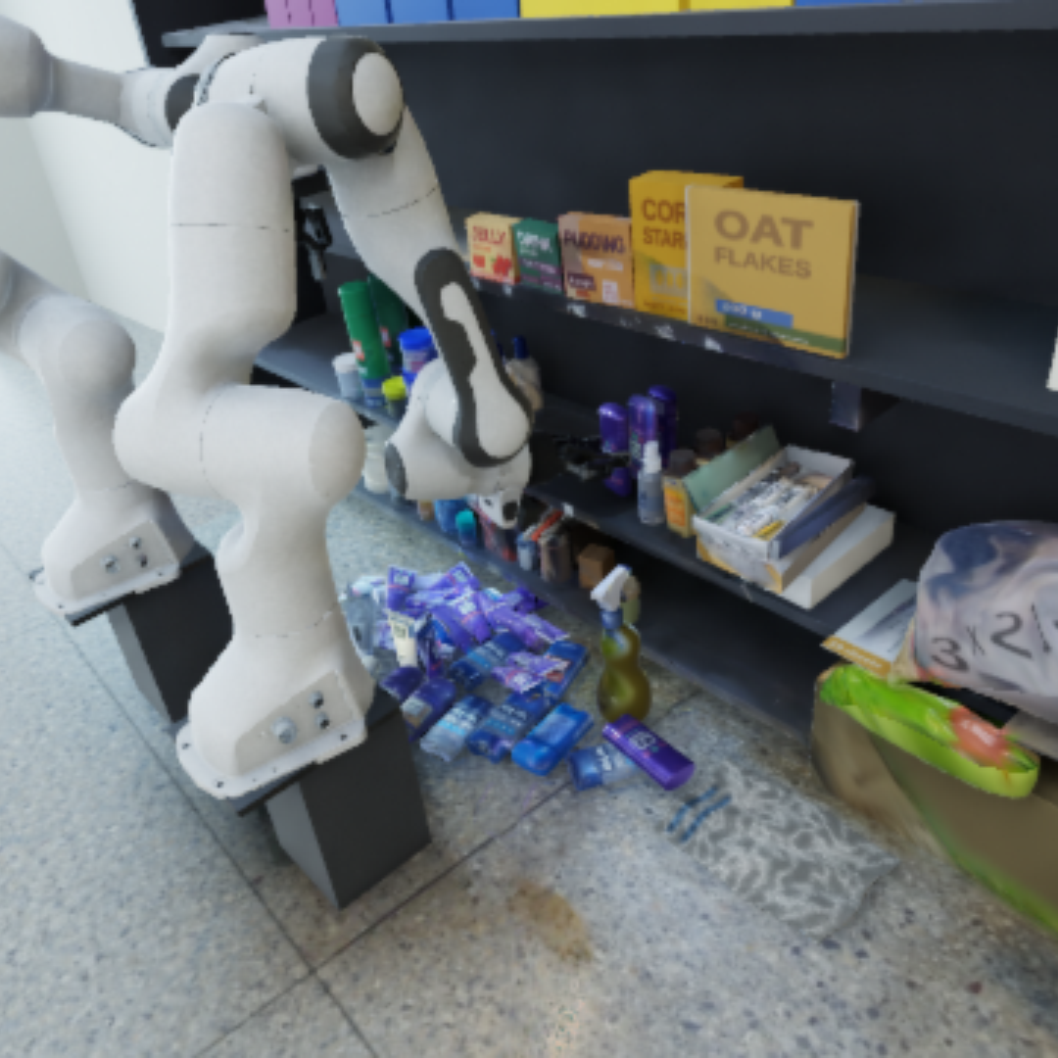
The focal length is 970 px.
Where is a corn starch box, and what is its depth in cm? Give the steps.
Pixel: (653, 257)
Edge pixels: (675, 316), (687, 173)
Apparent size = √((687 − 675)² + (316 − 173)²) = 144 px
True size ≈ 15.5 cm
Depth = focal length × true size ÷ apparent size = 970 × 15.5 ÷ 144 = 104.4 cm
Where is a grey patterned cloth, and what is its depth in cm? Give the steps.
Pixel: (783, 868)
Edge pixels: (690, 793), (860, 904)
Apparent size = √((860 − 690)² + (904 − 793)²) = 203 px
True size ≈ 23.5 cm
Depth = focal length × true size ÷ apparent size = 970 × 23.5 ÷ 203 = 112.3 cm
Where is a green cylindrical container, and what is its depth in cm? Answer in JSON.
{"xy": [362, 310], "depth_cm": 163.3}
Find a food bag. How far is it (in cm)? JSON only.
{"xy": [988, 756], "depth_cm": 94.6}
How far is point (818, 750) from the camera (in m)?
1.19
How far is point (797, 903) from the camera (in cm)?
107.8
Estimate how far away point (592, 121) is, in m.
1.37
